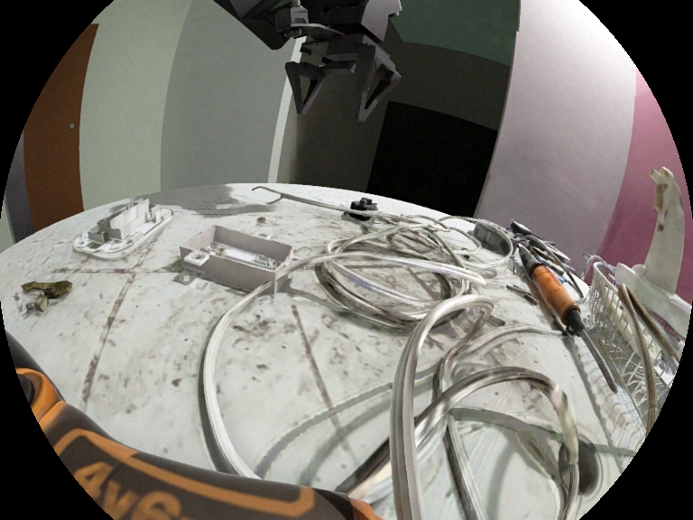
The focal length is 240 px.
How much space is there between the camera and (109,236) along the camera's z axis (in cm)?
13.7

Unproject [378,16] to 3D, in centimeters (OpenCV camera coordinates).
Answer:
(3.9, -29.7, 18.4)

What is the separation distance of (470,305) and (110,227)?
0.263 meters

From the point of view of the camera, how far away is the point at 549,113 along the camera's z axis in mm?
656

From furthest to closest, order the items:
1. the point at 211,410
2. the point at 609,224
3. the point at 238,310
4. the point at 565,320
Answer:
the point at 609,224, the point at 565,320, the point at 238,310, the point at 211,410

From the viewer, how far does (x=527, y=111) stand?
0.710 m

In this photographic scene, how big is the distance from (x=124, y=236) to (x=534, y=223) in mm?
1299

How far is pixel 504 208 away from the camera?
922 mm

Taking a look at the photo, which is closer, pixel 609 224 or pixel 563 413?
pixel 563 413

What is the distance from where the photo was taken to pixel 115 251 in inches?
4.93

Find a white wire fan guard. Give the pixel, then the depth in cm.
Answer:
(612, 287), 12.8 cm

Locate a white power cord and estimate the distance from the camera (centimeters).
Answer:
(295, 265), 14.2 centimeters

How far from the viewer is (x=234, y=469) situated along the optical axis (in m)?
0.047

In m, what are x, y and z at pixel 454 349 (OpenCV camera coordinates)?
(0.061, 0.051, 0.120)

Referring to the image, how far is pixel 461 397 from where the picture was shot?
0.079 metres

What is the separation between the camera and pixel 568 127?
633 millimetres

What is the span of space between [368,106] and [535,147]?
102.2cm

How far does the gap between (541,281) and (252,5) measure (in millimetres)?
696

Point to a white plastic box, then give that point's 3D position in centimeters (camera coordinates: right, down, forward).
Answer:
(234, 250), at (-8.7, -0.7, 17.2)

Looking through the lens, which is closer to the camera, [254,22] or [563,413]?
[563,413]
